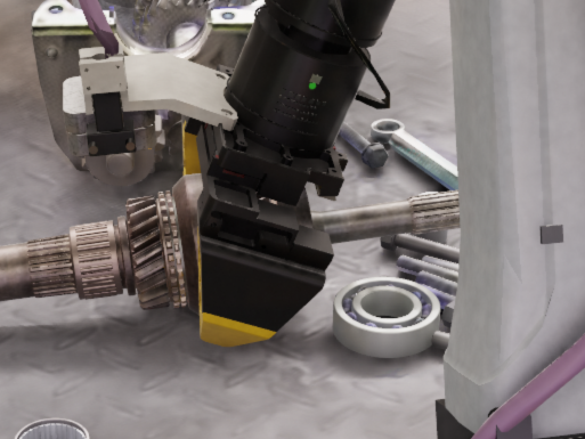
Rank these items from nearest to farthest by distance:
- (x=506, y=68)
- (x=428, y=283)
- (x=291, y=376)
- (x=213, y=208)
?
(x=506, y=68), (x=213, y=208), (x=291, y=376), (x=428, y=283)

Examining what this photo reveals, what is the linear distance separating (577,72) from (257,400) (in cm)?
34.1

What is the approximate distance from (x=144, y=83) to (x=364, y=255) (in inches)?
6.84

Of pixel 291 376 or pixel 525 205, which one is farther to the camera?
pixel 291 376

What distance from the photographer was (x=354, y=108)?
1.071m

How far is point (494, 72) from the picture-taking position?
50.3 cm

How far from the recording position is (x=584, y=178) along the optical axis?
1.660ft

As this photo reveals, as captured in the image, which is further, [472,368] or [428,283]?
[428,283]

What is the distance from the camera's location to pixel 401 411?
79.7 cm

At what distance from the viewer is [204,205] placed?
0.771 m

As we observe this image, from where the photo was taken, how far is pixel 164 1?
101.4 centimetres

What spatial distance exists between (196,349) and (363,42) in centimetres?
17.0

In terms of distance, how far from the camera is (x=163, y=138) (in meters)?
0.939

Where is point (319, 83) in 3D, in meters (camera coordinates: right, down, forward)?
(0.012, -0.061, 0.791)

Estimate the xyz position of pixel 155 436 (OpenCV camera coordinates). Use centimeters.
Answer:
(-6.1, 9.6, 77.8)

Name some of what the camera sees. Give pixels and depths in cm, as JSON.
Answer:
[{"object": "long gear shaft", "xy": [147, 242], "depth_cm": 82.8}, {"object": "dark grey bolt", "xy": [378, 159], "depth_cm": 99.8}, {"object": "ball bearing", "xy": [386, 336], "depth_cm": 82.6}]

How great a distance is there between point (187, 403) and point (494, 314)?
311mm

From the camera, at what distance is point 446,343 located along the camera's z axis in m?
0.835
